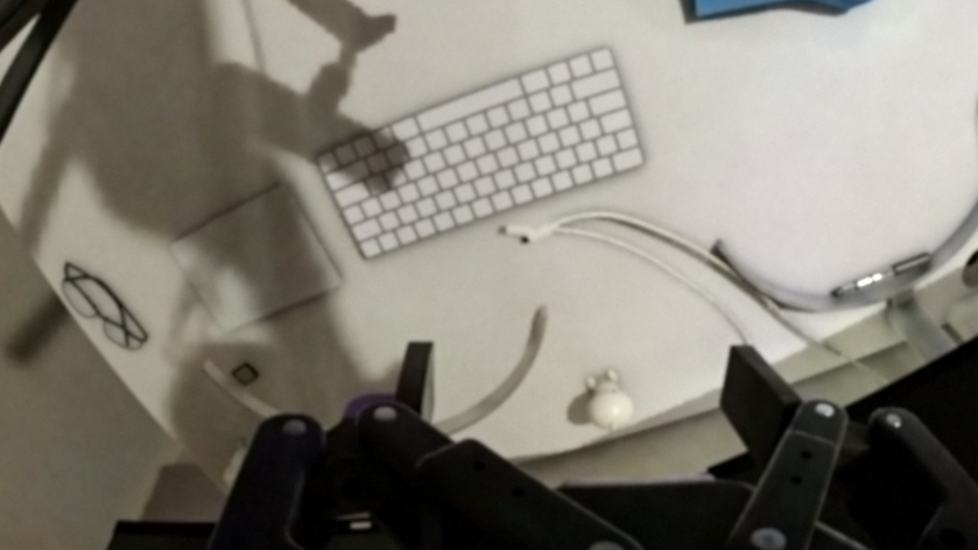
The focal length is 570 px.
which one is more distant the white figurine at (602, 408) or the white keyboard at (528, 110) the white figurine
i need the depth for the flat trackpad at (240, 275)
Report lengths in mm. 549 mm
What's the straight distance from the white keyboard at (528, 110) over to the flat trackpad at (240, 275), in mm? 332 mm
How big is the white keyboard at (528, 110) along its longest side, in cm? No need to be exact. 28 cm
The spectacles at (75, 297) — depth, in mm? 564 mm
